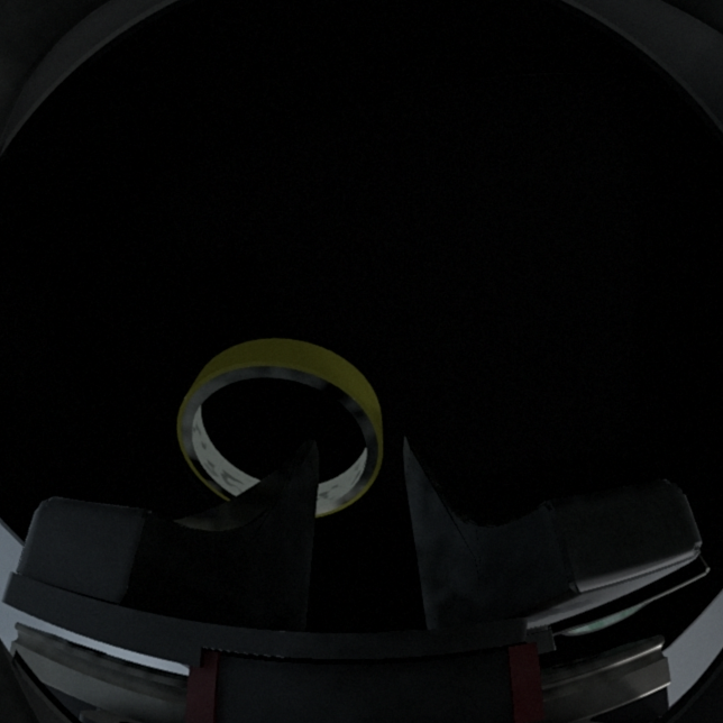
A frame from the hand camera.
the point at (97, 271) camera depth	13 cm
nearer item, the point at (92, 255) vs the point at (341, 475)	the point at (92, 255)
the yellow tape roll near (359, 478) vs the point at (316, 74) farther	the yellow tape roll near (359, 478)
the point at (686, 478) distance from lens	16 cm
